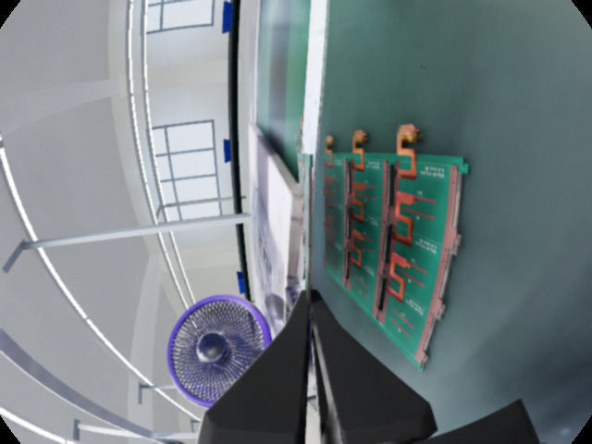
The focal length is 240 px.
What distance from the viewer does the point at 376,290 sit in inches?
6.09

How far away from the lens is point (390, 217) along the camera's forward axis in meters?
0.13

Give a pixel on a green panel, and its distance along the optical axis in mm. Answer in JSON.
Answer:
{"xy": [418, 228], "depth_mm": 111}

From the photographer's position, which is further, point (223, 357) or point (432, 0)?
point (223, 357)

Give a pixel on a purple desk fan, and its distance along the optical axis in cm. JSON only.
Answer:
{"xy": [216, 351], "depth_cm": 22.9}

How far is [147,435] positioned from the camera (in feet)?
2.39

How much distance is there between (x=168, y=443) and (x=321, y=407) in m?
1.69

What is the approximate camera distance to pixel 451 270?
95 mm

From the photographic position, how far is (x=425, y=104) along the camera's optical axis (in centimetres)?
9.6

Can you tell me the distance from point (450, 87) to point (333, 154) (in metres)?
0.12

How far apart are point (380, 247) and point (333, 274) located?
0.286 feet

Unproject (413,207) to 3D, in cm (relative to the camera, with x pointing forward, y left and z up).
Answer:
(11.3, -5.9, 0.7)

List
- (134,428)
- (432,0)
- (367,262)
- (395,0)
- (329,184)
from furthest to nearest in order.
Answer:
(134,428) > (329,184) > (367,262) > (395,0) > (432,0)

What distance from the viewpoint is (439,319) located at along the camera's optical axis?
0.10 metres

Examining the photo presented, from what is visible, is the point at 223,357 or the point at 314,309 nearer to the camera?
the point at 314,309

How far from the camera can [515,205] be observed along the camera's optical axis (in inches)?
2.41

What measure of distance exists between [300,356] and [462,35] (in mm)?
131

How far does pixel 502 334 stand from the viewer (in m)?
0.07

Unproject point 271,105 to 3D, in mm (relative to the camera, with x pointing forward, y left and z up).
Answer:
(437, 48, 227)
